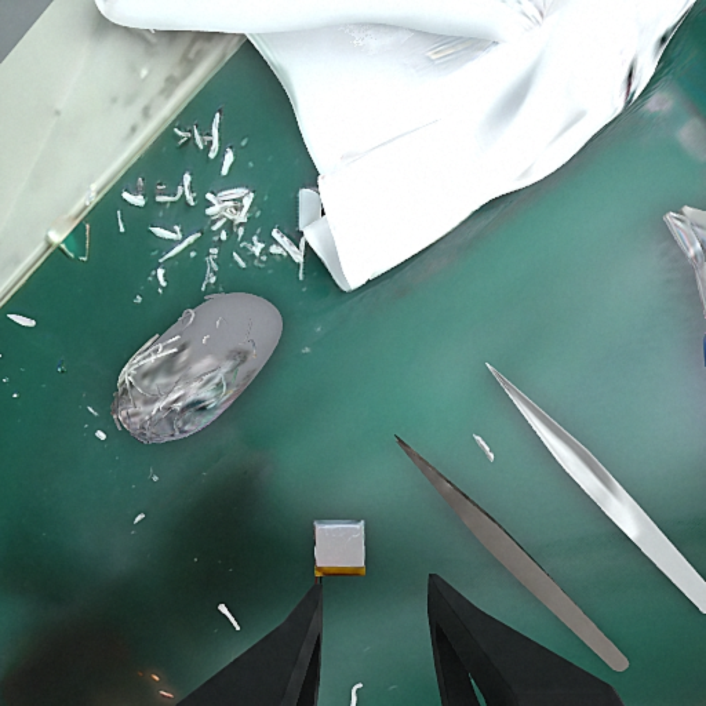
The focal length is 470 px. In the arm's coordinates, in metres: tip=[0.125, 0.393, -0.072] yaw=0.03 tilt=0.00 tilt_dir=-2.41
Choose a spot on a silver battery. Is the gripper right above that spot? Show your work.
Silver battery: at (342, 543)
Where the gripper would land: (372, 552)
Offset right in the image: about -0.011 m
Offset up in the image: about 0.006 m
Image right, in the arm's axes = (cos(yaw), sin(yaw)) = (cos(0.03), sin(0.03)) = (1.000, 0.030)
Image up, in the arm's axes = (-sin(yaw), cos(yaw)) = (-0.030, 1.000)
Move = offset right * image right + offset up * image up = -0.011 * (1.000, 0.030) + 0.006 * (-0.030, 1.000) = (-0.011, 0.006) m
Target = tip + move = (0.125, 0.393) + (-0.011, 0.006) = (0.114, 0.399) m
Distance to move = sqrt((-0.011)^2 + 0.006^2) = 0.013 m
Lined up (within 0.02 m)? 0.013 < 0.02, so yes
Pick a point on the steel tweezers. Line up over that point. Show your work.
Steel tweezers: at (583, 476)
Where the gripper would land: (372, 552)
Offset right in the image: about 0.074 m
Offset up in the image: about 0.033 m
Image right, in the arm's axes = (cos(yaw), sin(yaw)) = (cos(0.03), sin(0.03)) = (1.000, 0.030)
Image up, in the arm's axes = (-sin(yaw), cos(yaw)) = (-0.030, 1.000)
Move = offset right * image right + offset up * image up = 0.074 * (1.000, 0.030) + 0.033 * (-0.030, 1.000) = (0.073, 0.035) m
Target = tip + move = (0.125, 0.393) + (0.073, 0.035) = (0.198, 0.428) m
Distance to move = sqrt(0.073^2 + 0.035^2) = 0.081 m
Lined up to begin with (within 0.02 m)? 0.081 >= 0.02, so no
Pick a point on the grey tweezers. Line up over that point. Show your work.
Grey tweezers: at (476, 523)
Where the gripper would land: (372, 552)
Offset right in the image: about 0.037 m
Offset up in the image: about 0.016 m
Image right, in the arm's axes = (cos(yaw), sin(yaw)) = (cos(0.03), sin(0.03)) = (1.000, 0.030)
Image up, in the arm's axes = (-sin(yaw), cos(yaw)) = (-0.030, 1.000)
Move = offset right * image right + offset up * image up = 0.037 * (1.000, 0.030) + 0.016 * (-0.030, 1.000) = (0.037, 0.017) m
Target = tip + move = (0.125, 0.393) + (0.037, 0.017) = (0.162, 0.410) m
Distance to move = sqrt(0.037^2 + 0.017^2) = 0.041 m
Lined up to begin with (within 0.02 m)? 0.041 >= 0.02, so no
